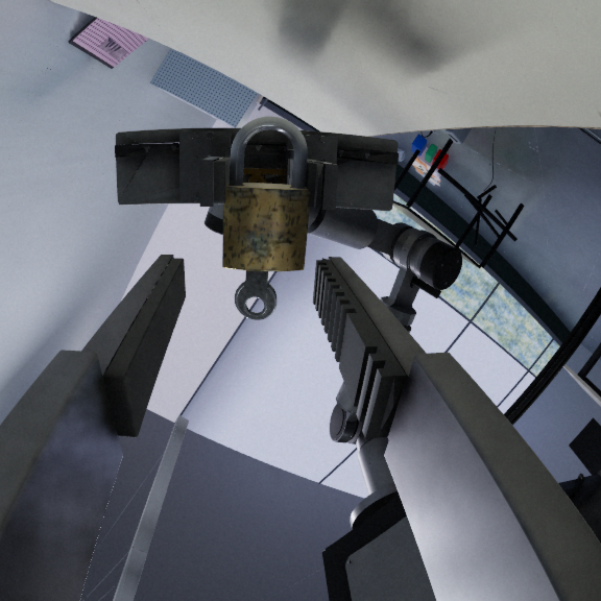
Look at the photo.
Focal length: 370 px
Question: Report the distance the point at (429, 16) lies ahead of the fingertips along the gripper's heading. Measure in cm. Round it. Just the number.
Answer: 9

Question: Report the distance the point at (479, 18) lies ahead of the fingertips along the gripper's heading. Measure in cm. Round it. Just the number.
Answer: 6

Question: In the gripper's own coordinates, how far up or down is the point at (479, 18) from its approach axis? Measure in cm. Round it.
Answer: up 11

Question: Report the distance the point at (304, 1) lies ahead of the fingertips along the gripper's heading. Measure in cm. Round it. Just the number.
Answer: 18

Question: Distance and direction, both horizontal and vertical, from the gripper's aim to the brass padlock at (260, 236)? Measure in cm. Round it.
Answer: right 0; up 1

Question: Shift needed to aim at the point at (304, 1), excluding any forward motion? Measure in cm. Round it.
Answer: right 4; up 15

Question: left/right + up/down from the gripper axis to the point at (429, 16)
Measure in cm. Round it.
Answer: right 9; up 11

